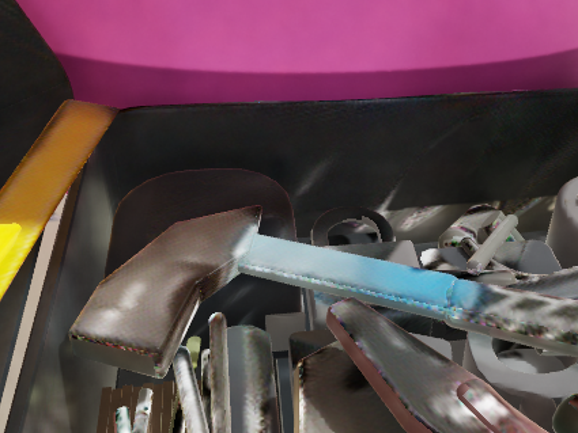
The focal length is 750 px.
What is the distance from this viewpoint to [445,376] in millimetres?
201

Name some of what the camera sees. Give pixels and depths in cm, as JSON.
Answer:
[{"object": "red pliers", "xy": [450, 421], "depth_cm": 18.9}, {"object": "hammer", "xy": [153, 296], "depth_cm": 23.3}]

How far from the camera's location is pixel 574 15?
0.292 meters

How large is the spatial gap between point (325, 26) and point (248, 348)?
4.72 inches

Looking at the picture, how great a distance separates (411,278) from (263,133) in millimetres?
108

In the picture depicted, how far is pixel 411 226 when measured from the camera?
0.353m

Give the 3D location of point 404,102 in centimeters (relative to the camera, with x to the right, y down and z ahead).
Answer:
(4.8, -4.8, 30.9)

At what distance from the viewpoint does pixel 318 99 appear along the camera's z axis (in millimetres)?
307

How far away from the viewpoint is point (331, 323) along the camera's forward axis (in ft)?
0.697

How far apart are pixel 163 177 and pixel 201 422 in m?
0.108

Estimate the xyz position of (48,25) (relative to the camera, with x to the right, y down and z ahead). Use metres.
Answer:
(-0.096, -0.076, 0.301)

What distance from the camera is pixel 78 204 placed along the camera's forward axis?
0.261 meters

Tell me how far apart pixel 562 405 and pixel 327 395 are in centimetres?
7.2

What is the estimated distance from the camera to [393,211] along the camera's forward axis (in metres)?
0.346

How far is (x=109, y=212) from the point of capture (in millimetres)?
311
